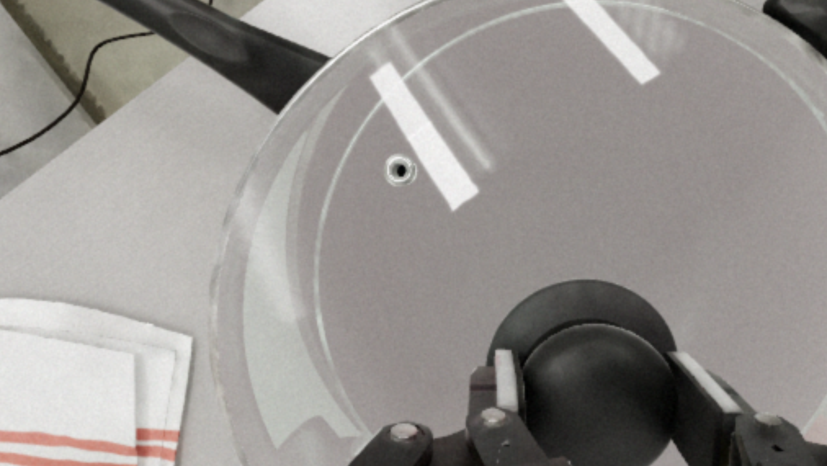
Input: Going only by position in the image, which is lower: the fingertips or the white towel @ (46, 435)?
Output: the white towel @ (46, 435)
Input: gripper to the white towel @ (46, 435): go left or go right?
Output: left
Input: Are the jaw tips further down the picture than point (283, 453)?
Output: no
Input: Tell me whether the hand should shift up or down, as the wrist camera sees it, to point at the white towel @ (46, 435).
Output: down
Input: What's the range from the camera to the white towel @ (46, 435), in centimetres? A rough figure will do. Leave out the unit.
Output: 35
